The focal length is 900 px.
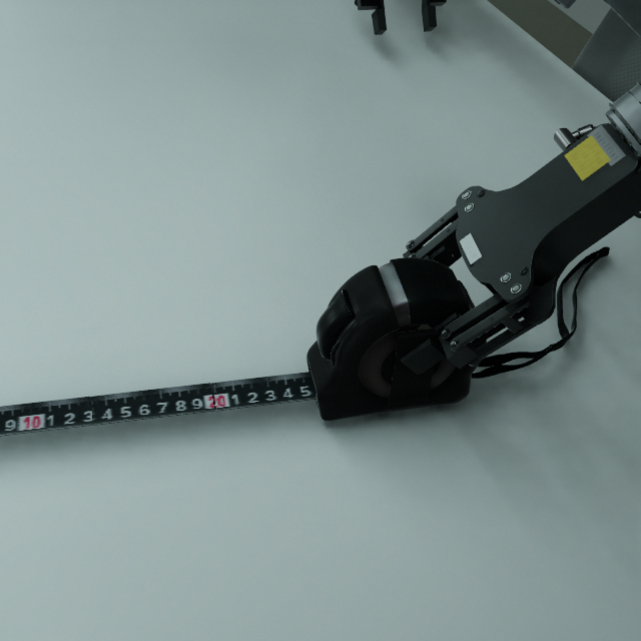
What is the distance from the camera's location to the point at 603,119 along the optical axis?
76.8 cm

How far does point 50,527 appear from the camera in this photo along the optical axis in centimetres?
45.4

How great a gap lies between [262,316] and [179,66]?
1.091 ft

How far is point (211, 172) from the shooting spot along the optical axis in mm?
684

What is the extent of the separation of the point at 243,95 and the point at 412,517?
1.435 ft

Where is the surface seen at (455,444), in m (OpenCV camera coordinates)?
(0.076, 0.070, 0.504)

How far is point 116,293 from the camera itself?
0.581 meters

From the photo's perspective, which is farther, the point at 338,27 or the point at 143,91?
the point at 338,27

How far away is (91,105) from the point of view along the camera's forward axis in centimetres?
74.6

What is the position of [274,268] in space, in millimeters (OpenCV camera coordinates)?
(-31, -35, 606)

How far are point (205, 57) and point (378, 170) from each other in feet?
0.742

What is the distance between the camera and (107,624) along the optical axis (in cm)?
41.7

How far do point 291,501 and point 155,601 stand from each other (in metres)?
0.087

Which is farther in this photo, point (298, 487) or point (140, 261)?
point (140, 261)

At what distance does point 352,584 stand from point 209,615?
0.070 metres

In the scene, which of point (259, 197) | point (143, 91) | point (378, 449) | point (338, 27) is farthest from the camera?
point (338, 27)

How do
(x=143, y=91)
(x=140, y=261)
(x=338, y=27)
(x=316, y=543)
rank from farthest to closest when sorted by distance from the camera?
(x=338, y=27), (x=143, y=91), (x=140, y=261), (x=316, y=543)

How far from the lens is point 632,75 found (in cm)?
80.9

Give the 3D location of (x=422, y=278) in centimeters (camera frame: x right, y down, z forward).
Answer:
(5.3, -2.2, 46.4)

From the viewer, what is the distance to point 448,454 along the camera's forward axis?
499 mm

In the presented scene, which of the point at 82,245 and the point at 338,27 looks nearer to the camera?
the point at 82,245

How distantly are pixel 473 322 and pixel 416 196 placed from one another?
24.3 centimetres

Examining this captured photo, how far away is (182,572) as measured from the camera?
439 mm
